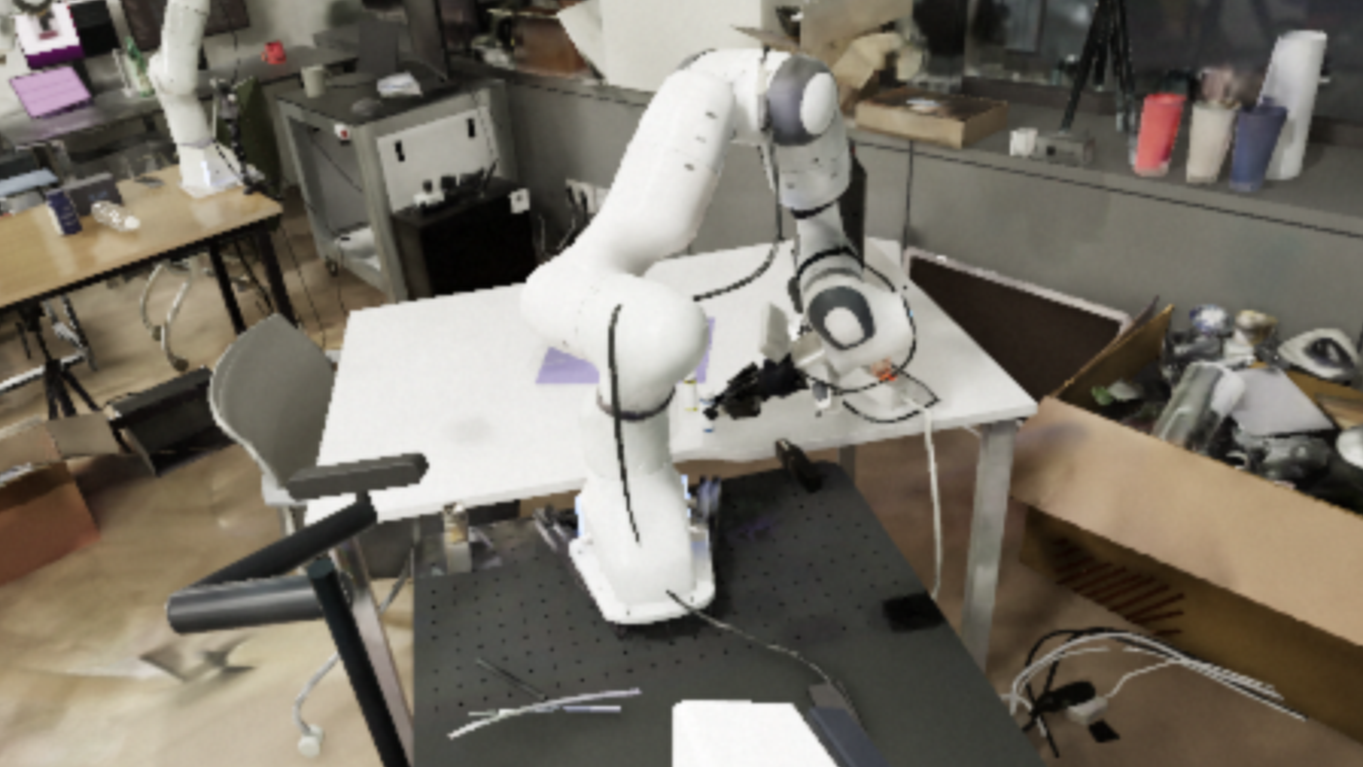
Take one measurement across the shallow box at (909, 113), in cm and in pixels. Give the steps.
Actual size: about 37.8 cm
Edges: (858, 106), (1003, 128)
Size in the image = sqrt((1003 - 858)^2 + (128 - 106)^2) = 147 px
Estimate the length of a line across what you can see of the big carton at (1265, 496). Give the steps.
Actual size: about 70.4 cm
Edges: (1183, 650), (1348, 341)
Size in the image = sqrt((1348 - 1183)^2 + (650 - 341)^2) = 350 px
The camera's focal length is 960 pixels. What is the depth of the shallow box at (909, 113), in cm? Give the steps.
Depth = focal length * actual size / size in the image = 960 * 37.8 / 147 = 246.9 cm
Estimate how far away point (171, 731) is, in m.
2.210
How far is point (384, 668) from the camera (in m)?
1.783
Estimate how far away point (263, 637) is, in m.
2.437
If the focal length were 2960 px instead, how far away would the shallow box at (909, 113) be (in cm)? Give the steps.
Depth = focal length * actual size / size in the image = 2960 * 37.8 / 147 = 761.1 cm
